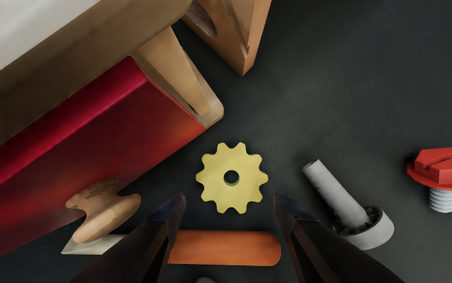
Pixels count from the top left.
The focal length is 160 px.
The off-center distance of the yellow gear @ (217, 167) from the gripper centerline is 0.3 inches to the left.
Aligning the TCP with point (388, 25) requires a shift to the right.
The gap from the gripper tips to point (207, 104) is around 2.5 inches.
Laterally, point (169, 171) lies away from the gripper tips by 1.9 inches to the left.
